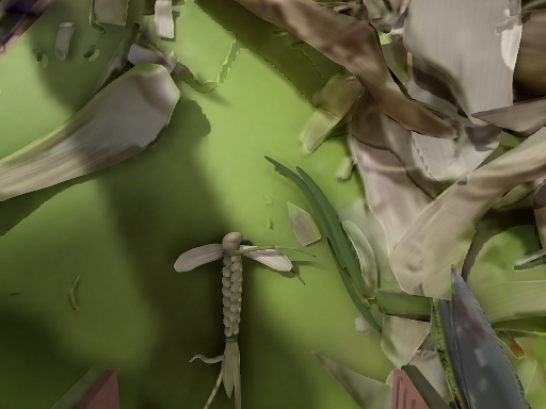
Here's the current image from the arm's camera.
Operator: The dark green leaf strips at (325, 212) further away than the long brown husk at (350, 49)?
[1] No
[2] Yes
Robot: [2]
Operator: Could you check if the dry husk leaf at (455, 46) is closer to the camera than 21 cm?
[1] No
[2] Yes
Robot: [2]
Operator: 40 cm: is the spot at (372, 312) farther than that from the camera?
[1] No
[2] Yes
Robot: [1]
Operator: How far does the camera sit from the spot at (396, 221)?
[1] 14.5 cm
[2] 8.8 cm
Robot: [1]
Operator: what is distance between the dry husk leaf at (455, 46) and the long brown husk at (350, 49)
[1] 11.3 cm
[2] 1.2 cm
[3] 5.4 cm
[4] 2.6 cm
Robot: [3]
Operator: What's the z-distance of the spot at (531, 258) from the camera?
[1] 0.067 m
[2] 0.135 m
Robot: [2]
